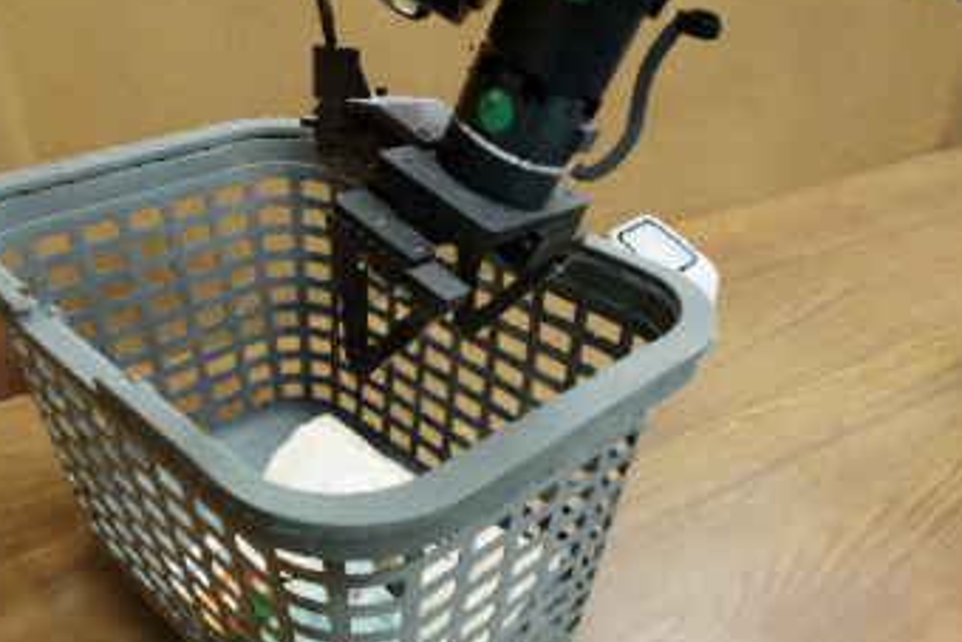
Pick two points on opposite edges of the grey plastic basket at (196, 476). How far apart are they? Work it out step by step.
Actual size: about 45.3 cm
Opposite edges: (145, 141), (582, 614)
Size in pixels = sqrt((582 - 145)^2 + (614 - 141)^2) = 644 px
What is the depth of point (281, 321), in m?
1.015
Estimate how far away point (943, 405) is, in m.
0.954
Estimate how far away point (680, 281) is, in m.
0.541
